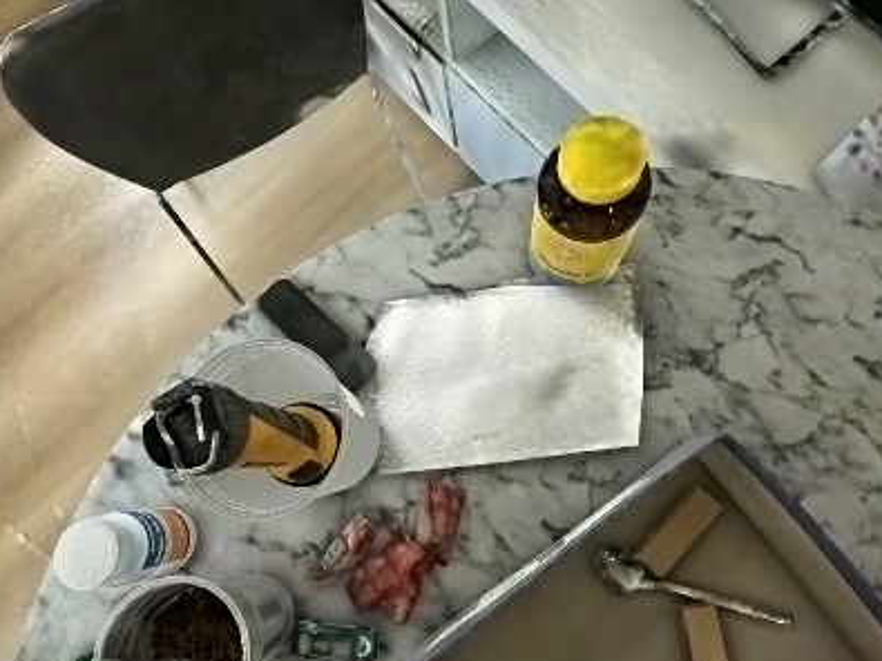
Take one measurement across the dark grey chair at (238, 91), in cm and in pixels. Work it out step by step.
Real size: about 40.9 cm
Endpoints: (102, 169), (365, 20)
Apparent size = sqrt((365 - 102)^2 + (169 - 20)^2) = 302 px
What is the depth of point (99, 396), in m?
1.303
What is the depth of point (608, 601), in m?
0.465
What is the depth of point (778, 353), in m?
0.501
